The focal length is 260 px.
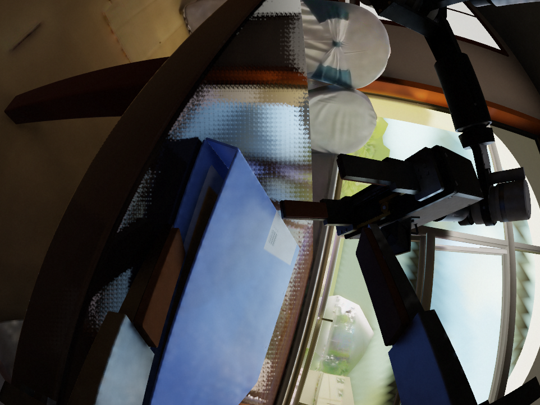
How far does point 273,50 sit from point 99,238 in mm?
201

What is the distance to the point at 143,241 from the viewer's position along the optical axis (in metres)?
0.097

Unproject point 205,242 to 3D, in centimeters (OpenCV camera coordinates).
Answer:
(-2.8, 1.7, 11.2)

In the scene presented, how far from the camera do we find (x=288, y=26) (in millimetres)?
232

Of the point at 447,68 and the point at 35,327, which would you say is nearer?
the point at 35,327

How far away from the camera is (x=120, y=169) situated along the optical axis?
9.2 centimetres

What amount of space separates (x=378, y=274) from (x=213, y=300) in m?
0.089

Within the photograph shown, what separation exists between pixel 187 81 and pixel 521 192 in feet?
1.255

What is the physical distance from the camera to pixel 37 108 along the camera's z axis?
37.1cm

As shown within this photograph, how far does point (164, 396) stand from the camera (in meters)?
0.100

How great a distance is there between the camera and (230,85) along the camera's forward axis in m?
0.144

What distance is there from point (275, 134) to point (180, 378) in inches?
8.71

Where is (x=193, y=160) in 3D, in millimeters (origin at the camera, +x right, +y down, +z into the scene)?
(-37, -21, 123)

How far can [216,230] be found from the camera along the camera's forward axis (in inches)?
4.70

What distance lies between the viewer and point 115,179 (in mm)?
90

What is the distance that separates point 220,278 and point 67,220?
8.4 cm

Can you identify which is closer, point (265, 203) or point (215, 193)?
point (215, 193)

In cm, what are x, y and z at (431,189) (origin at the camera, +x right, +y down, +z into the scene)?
(12.6, -0.9, 18.0)

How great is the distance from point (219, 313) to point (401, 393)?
0.372 ft

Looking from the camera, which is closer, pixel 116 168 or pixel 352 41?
pixel 116 168

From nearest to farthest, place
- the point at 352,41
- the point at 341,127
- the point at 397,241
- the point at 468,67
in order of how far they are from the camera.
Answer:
1. the point at 397,241
2. the point at 468,67
3. the point at 352,41
4. the point at 341,127

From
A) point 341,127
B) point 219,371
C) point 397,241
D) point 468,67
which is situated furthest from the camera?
point 341,127

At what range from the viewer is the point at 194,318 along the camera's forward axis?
11.7 centimetres
